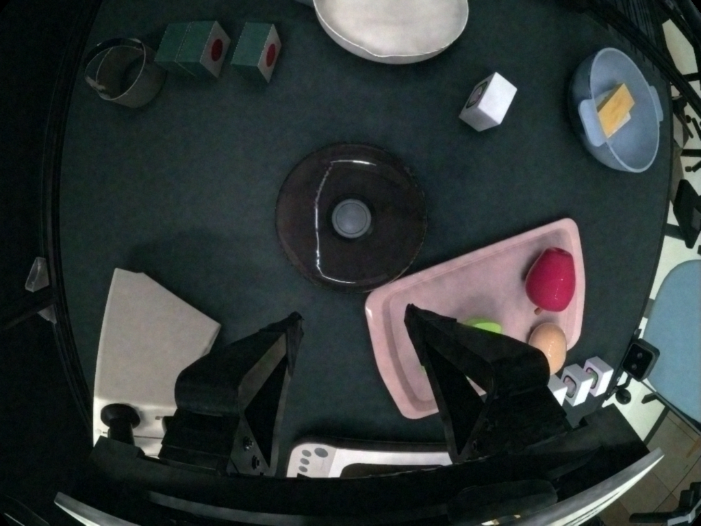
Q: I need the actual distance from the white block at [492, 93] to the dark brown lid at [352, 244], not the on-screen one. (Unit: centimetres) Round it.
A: 15 cm
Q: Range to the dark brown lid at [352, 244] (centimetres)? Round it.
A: 21 cm
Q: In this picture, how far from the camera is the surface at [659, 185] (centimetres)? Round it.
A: 23 cm
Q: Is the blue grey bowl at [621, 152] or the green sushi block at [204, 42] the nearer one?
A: The green sushi block
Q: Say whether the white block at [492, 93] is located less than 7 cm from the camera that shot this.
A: No
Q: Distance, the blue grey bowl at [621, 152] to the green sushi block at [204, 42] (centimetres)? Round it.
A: 39 cm
